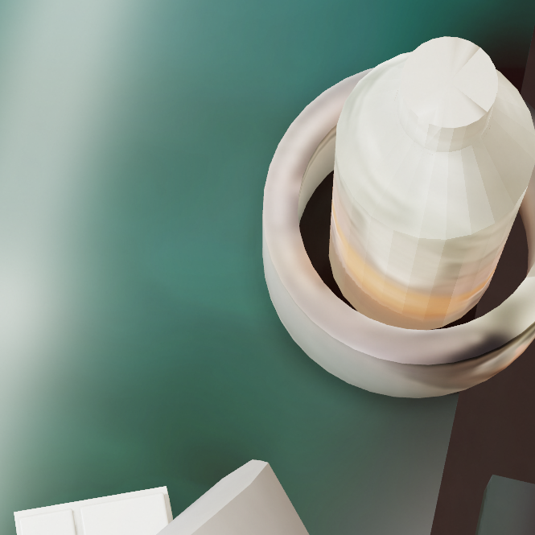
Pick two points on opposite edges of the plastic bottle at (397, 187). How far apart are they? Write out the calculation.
Physical span ≈ 5.4 cm
Endpoints: (333, 174), (517, 213)
Span in the image = √((517 - 333)² + (213 - 174)²) = 188 px
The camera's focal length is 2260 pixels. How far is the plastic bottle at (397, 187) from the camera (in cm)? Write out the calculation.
Distance from the camera = focal length · physical span / span in the image = 2260 · 5.4 / 188 = 64.9 cm
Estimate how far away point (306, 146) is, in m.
0.718
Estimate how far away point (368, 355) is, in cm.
70.0
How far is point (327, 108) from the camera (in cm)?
72.2
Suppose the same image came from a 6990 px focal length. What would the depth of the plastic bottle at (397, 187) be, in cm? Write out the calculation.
Distance from the camera = focal length · physical span / span in the image = 6990 · 5.4 / 188 = 200.8 cm
